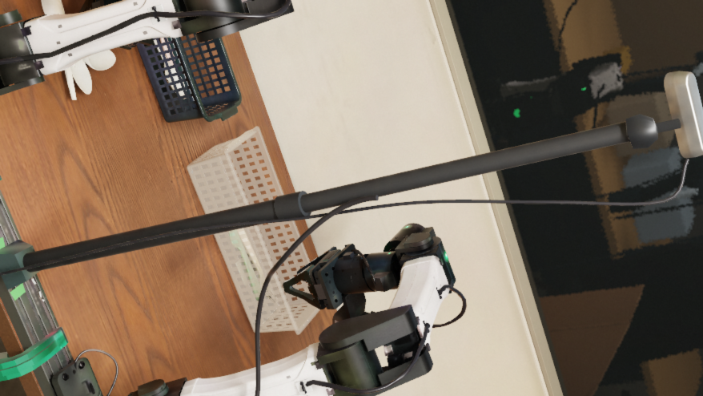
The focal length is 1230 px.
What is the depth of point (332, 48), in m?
2.16
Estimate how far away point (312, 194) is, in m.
1.38
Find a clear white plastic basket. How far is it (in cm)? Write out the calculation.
Position in the image: (217, 188)
Endpoints: (195, 189), (271, 160)
Size in pixels = sqrt((271 - 195)^2 + (189 - 160)^2) = 81 px
Real size ≈ 14.2 cm
Depth = focal length * real size / size in pixels = 1230 * 14.2 / 81 = 215.6 cm
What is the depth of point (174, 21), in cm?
138.1
